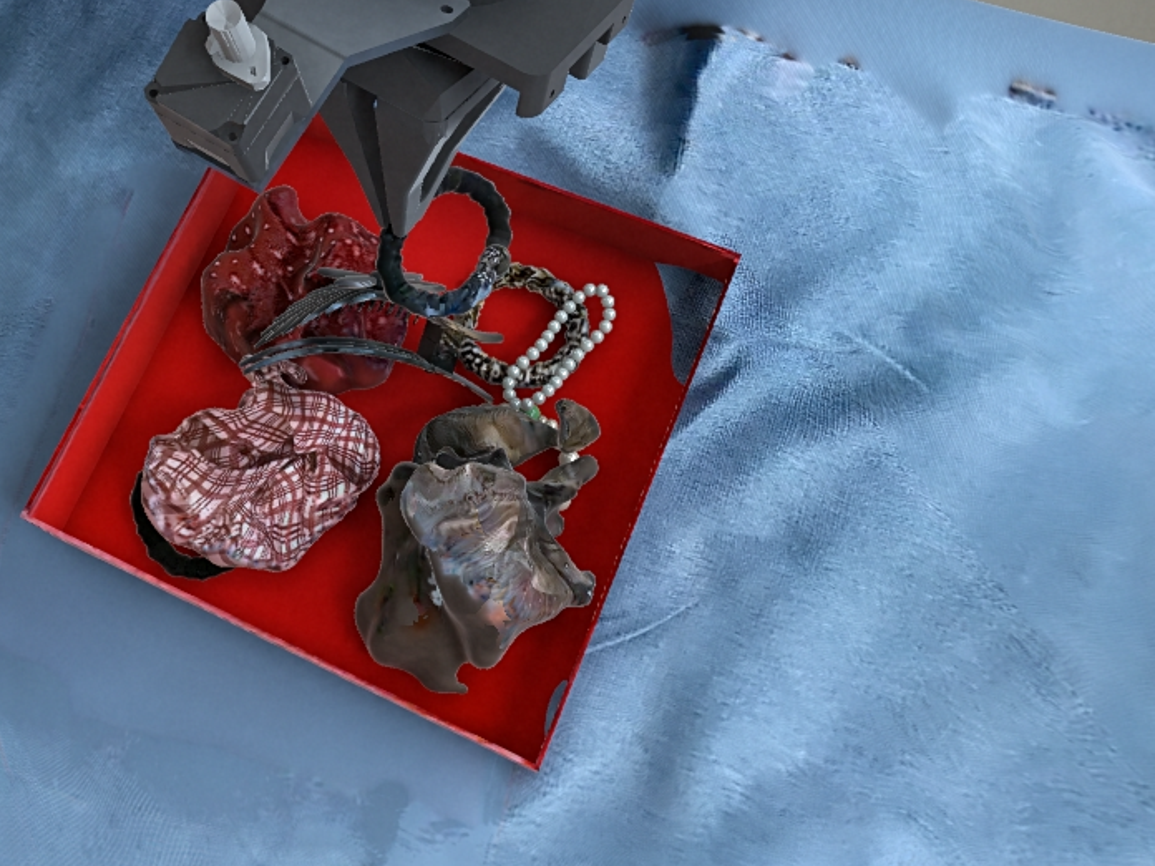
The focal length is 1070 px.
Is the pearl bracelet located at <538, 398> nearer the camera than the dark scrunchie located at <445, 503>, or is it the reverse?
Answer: the dark scrunchie
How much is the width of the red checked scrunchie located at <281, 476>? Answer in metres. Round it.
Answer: about 0.09 m
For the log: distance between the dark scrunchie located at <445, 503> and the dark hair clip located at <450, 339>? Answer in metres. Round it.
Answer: about 0.09 m
